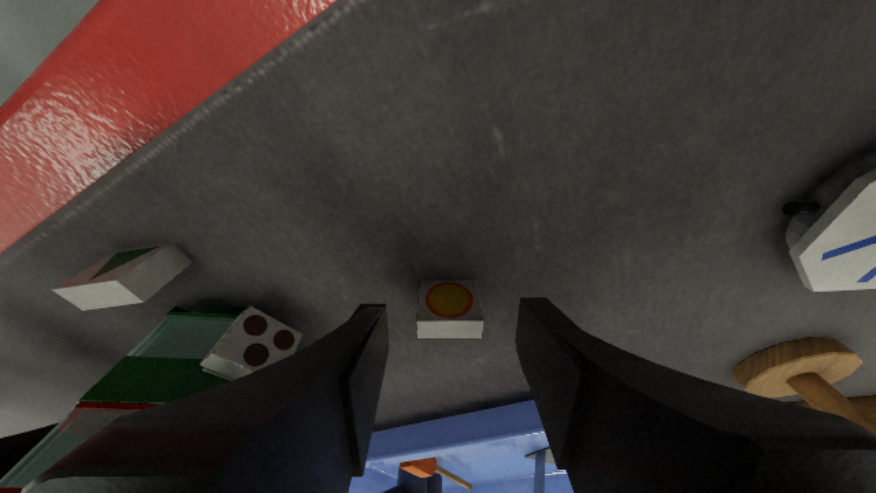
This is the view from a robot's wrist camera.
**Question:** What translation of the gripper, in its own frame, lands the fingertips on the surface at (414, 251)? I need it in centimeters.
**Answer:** left 1.7, up 2.4, forward 2.5

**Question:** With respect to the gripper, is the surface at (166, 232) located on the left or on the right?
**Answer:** left

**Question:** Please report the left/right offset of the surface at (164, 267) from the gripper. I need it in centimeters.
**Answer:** left 12.8

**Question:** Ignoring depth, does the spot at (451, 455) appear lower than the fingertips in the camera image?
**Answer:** yes

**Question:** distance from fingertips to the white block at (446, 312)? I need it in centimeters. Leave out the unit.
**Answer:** 1.3

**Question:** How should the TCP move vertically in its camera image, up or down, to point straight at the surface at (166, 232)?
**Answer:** up

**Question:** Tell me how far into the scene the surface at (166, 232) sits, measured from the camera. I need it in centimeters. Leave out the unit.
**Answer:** 11.6

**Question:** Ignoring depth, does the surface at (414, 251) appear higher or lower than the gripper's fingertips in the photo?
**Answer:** higher

